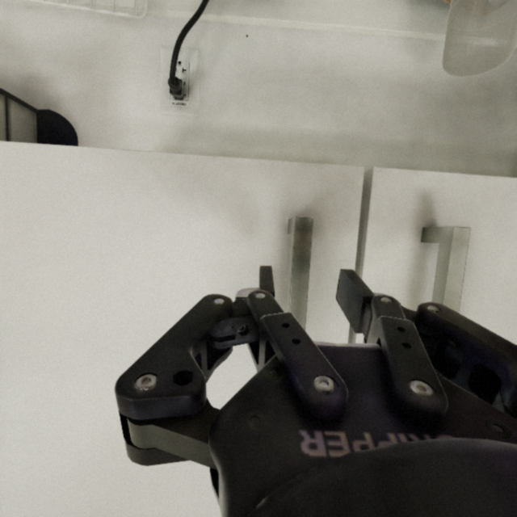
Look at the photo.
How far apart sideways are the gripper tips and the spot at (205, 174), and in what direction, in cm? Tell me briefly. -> About 6.9 cm to the left.
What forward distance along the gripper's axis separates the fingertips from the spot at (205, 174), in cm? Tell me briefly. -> Still 5.6 cm.
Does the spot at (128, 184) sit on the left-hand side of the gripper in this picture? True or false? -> true
